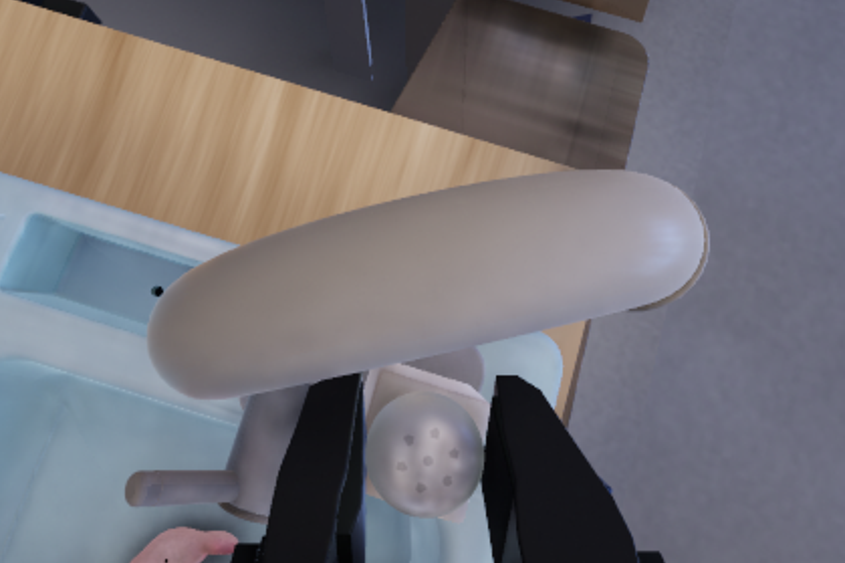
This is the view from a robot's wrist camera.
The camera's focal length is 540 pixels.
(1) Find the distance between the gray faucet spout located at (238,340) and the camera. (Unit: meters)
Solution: ~0.060 metres.
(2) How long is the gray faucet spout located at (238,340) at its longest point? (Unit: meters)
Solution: ~0.071 metres.
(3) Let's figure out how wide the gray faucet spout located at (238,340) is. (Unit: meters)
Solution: ~0.018 metres.
